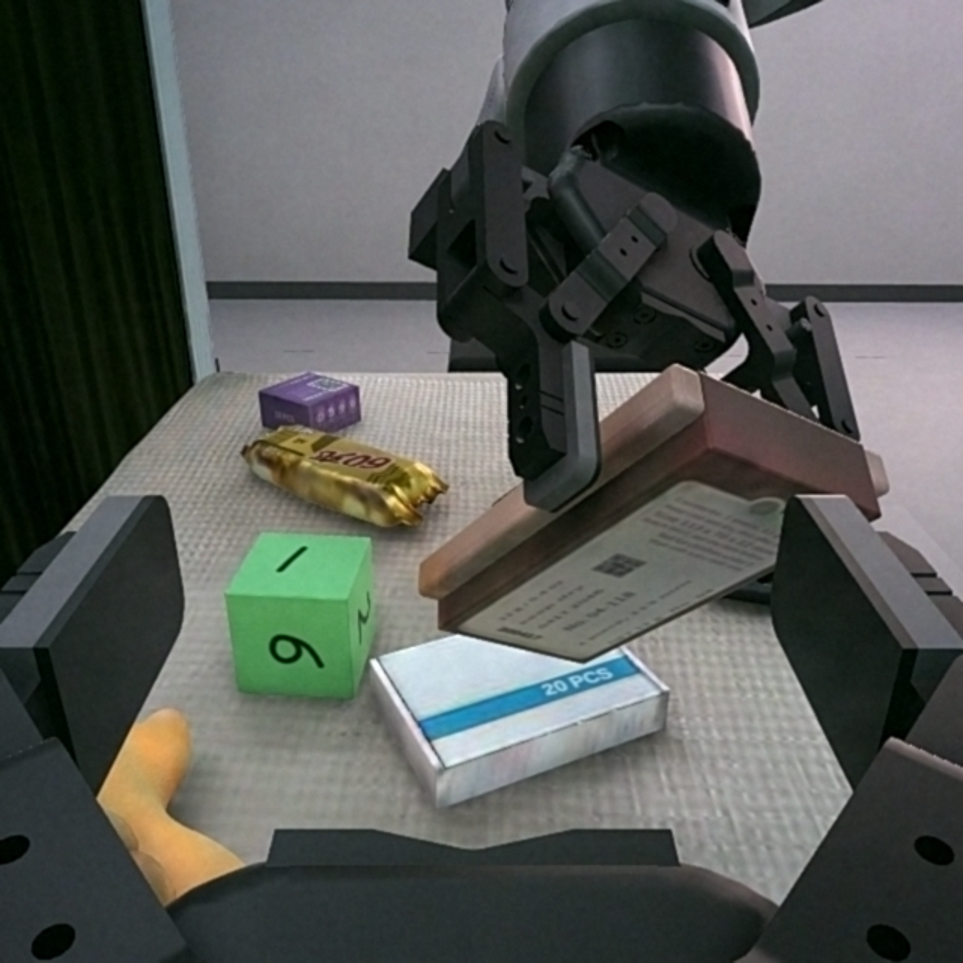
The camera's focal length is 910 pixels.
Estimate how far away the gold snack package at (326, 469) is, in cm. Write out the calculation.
Real size ≈ 15.6 cm
Opposite edges: (251, 444), (429, 503)
Apparent size = √((429 − 251)² + (503 − 444)²) = 188 px
Distance from the camera = focal length × real size ÷ apparent size = 910 × 15.6 ÷ 188 = 75.5 cm
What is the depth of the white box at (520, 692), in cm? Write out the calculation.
Real size ≈ 13.5 cm
Opposite edges: (395, 737), (630, 653)
Apparent size = √((630 − 395)² + (737 − 653)²) = 250 px
Distance from the camera = focal length × real size ÷ apparent size = 910 × 13.5 ÷ 250 = 49.1 cm
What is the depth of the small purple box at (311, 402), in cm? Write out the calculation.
Real size ≈ 9.4 cm
Opposite edges: (258, 398), (360, 406)
Apparent size = √((360 − 258)² + (406 − 398)²) = 102 px
Distance from the camera = focal length × real size ÷ apparent size = 910 × 9.4 ÷ 102 = 83.9 cm
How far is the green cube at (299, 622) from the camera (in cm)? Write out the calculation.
Real size ≈ 9.1 cm
Opposite edges: (296, 694), (303, 534)
Apparent size = √((303 − 296)² + (694 − 534)²) = 160 px
Distance from the camera = focal length × real size ÷ apparent size = 910 × 9.1 ÷ 160 = 51.8 cm
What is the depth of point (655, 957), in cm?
6.0
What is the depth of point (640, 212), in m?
0.251
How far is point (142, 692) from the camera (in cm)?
11.6
